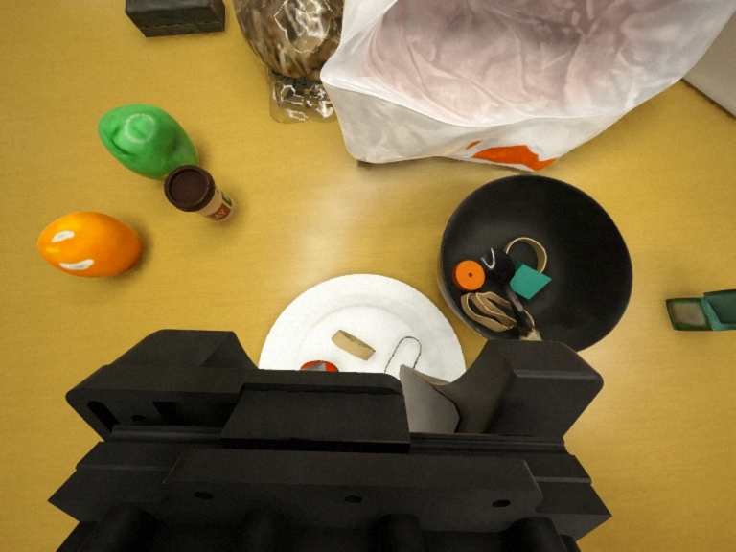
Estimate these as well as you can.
Let me check the distance from the black spoon near [492, 262] to point [531, 11]. No need to be exact. Write numbers in words.
Thirty-seven centimetres
Let me check the distance from point [705, 413] to the green fruit near [150, 153]. No need to be exact. Write numbers in words.
Sixty-seven centimetres
Let me check the distance from the orange fruit near [119, 248] to the small orange toy near [472, 281]. No need to be exact. Write numbers in words.
Forty-one centimetres
Let me check the distance from point [484, 62] to the teal block near [525, 281]. No need to be exact. Write numbers in words.
Thirty-one centimetres
Let me check the distance from the rubber band near [492, 323] to point [2, 177]. No need to be exact. Write numbers in words.
Sixty-eight centimetres
